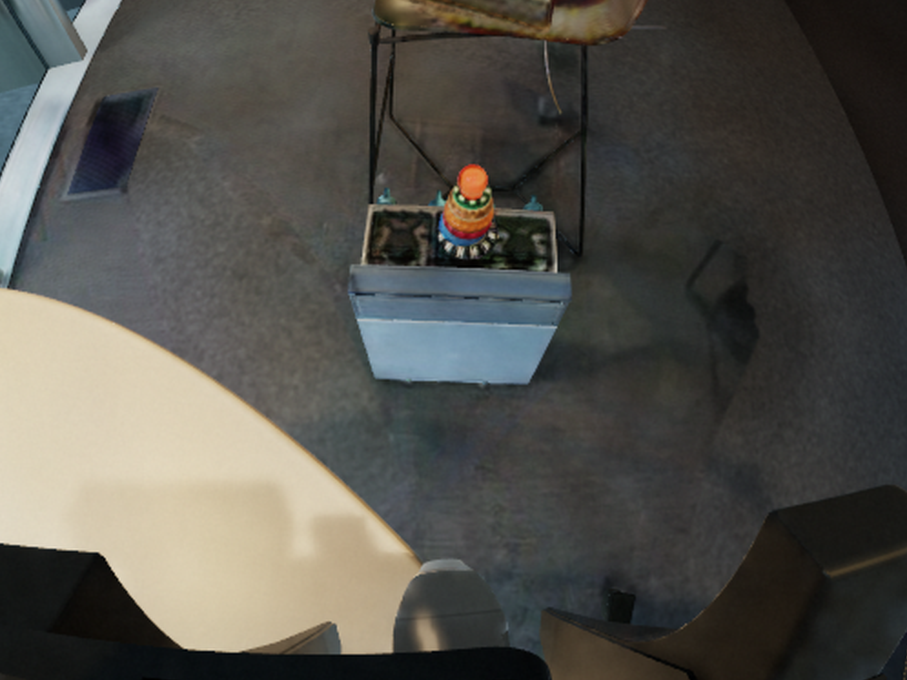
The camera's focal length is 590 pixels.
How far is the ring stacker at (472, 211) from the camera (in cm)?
103.0
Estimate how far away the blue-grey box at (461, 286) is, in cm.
96.7
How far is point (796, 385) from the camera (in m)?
1.397
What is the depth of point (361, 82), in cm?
171.6
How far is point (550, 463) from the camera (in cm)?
132.3
